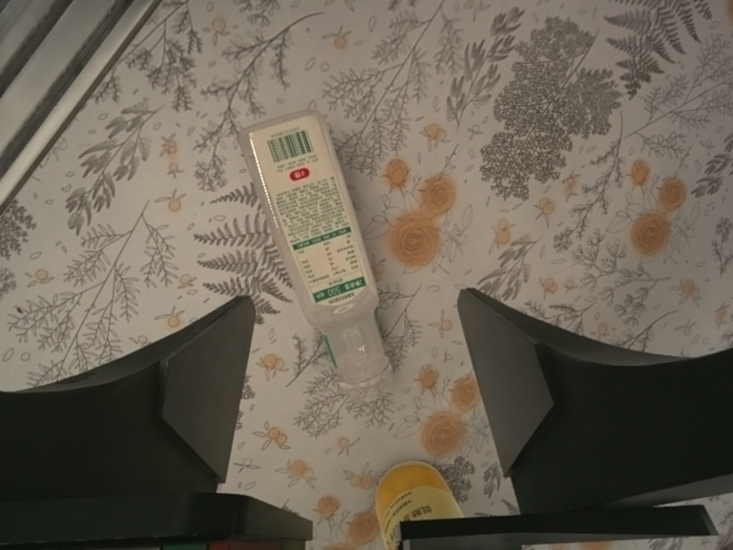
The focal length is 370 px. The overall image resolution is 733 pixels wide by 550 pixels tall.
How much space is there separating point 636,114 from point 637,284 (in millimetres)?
151

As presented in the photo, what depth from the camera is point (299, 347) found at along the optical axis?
0.993 feet

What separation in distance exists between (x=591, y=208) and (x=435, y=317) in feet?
0.555

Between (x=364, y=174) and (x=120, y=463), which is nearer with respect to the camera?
(x=120, y=463)

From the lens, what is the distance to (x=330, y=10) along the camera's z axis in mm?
283

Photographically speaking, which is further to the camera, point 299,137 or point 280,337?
point 280,337

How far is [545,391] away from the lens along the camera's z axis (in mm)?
86

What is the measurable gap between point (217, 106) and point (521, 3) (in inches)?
10.17

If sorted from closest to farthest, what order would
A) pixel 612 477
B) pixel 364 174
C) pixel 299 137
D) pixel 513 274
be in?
pixel 612 477, pixel 299 137, pixel 364 174, pixel 513 274

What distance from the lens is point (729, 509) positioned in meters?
0.378

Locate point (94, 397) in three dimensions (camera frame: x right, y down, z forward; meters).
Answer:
(-0.050, 0.022, 0.068)

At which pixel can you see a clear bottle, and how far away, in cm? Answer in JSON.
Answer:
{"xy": [321, 270], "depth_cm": 24.6}

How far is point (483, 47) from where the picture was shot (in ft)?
0.989

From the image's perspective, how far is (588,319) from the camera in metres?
0.337

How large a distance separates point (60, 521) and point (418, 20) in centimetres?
34.9

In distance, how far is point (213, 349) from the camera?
114mm

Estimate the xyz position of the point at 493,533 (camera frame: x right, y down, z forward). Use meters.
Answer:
(0.024, 0.049, 0.071)

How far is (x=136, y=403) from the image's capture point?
80 mm
